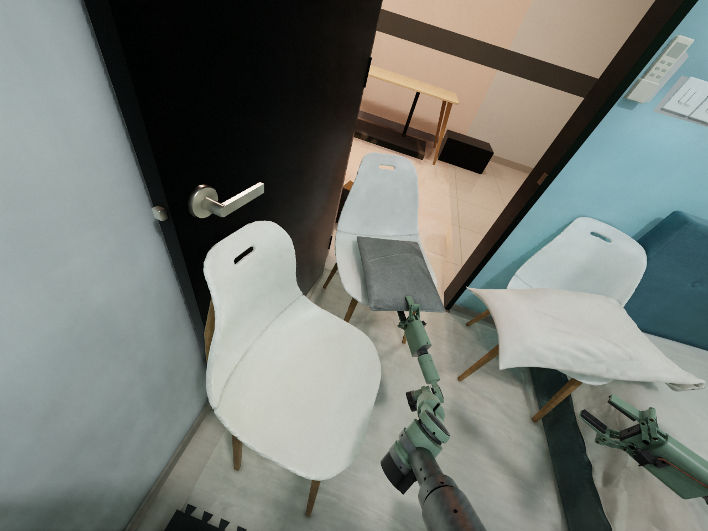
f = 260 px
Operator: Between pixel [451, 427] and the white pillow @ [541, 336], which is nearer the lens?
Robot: white pillow @ [541, 336]
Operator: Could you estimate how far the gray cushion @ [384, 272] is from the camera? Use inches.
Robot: 40.8
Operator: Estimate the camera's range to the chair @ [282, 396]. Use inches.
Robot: 28.0
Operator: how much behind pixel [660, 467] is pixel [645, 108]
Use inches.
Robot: 13.3
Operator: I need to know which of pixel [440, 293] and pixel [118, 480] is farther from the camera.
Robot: pixel [440, 293]
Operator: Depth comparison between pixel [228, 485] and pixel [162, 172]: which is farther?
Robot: pixel [228, 485]
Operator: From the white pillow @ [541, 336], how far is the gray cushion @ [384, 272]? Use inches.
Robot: 22.4
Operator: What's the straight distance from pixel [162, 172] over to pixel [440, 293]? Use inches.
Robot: 65.6
